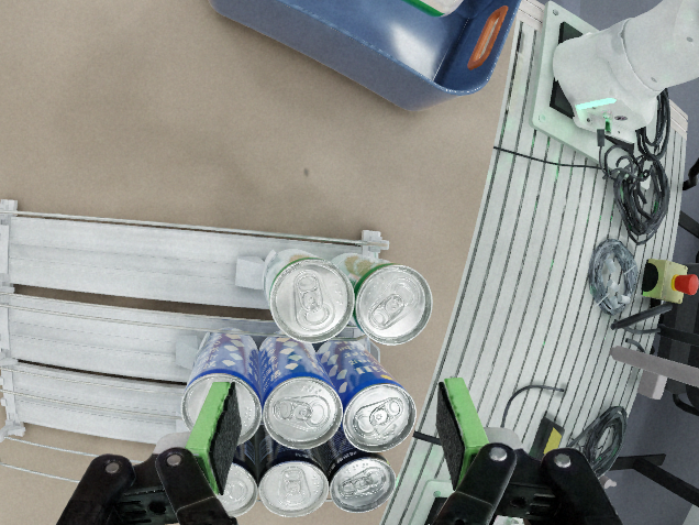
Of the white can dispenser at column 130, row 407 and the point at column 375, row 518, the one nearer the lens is the white can dispenser at column 130, row 407.
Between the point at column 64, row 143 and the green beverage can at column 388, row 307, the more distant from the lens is the point at column 64, row 143.
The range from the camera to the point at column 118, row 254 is thirty-four centimetres.
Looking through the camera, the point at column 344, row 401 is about twenty-seven centimetres away.
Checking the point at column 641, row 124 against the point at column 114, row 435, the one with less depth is the point at column 114, row 435.
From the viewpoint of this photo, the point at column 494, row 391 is sixty-two centimetres away.
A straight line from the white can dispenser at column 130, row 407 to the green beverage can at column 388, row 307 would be twenty-eight centimetres long.
